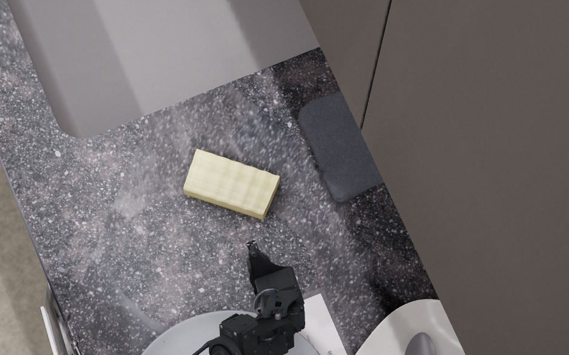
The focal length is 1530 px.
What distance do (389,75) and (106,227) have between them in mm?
802

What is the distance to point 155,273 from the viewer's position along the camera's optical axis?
187.1 centimetres

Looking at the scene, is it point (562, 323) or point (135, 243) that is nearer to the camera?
point (562, 323)

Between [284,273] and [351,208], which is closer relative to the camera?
[284,273]

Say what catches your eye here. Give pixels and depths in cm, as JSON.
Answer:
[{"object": "yellow sponge", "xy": [229, 181], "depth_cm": 187.5}]

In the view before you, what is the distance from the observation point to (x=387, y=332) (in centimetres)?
184.0

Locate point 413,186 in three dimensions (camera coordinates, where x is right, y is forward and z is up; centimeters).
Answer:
(10.3, 122.1, -0.7)

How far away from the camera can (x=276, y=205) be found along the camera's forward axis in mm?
1900

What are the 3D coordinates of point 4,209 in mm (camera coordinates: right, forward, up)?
(-518, 2826, -59)

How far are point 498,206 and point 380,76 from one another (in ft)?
0.695

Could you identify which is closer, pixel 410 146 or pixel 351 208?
pixel 410 146

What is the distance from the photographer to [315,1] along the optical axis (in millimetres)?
1307

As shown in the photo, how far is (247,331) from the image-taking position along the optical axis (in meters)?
1.600

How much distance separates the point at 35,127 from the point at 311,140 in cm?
34.9

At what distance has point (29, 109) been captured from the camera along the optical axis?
1929 mm

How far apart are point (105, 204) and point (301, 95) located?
286 mm

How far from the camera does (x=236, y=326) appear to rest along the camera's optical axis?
160.4 cm

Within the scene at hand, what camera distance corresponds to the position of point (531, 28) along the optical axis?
31.95 inches
